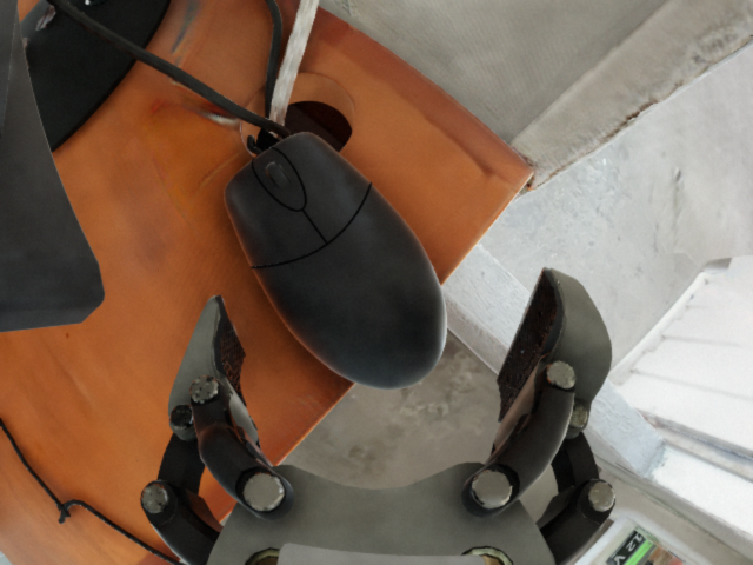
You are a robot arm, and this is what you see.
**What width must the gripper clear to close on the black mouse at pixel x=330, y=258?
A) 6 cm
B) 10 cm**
A

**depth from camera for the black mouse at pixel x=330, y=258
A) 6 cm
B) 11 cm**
B

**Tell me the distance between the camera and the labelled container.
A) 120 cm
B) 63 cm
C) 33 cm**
B

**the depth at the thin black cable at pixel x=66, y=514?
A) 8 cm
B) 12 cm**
B

